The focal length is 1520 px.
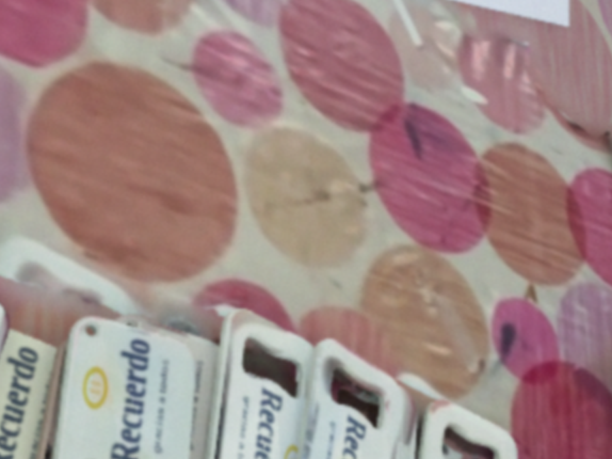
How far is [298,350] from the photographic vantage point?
538mm

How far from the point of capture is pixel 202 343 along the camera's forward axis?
1.695 feet

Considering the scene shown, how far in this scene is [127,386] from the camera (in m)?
0.489

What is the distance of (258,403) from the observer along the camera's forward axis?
515 mm

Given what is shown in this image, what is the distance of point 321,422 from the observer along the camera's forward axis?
0.527 meters

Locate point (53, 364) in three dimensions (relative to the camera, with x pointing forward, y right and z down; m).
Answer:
(0.488, -0.081, 0.043)

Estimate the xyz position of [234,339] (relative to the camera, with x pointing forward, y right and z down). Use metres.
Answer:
(0.518, -0.024, 0.038)

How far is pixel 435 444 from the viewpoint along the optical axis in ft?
1.869

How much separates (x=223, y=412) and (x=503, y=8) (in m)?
0.290

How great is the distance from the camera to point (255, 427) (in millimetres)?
510

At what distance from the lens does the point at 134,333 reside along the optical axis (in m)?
0.499
